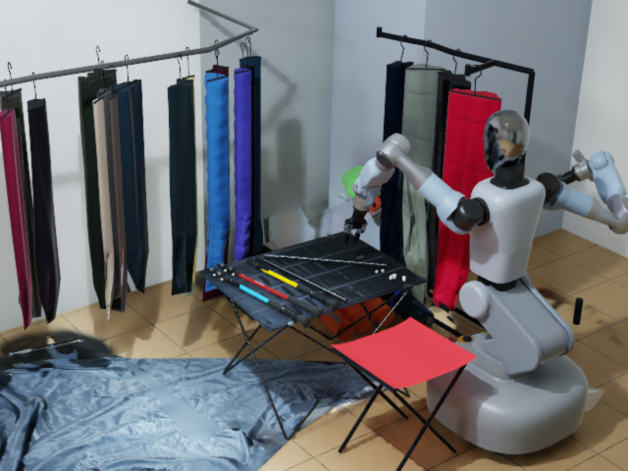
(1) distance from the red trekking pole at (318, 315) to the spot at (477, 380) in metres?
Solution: 0.67 metres
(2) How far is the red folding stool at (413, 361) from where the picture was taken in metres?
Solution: 3.88 metres
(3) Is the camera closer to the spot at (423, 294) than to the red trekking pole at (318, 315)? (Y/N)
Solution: N
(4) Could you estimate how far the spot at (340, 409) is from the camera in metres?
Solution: 4.34 metres
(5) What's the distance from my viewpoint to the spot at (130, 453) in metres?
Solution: 4.01 metres
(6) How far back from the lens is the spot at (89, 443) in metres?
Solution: 4.02 metres
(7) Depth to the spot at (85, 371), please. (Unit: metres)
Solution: 4.51 metres
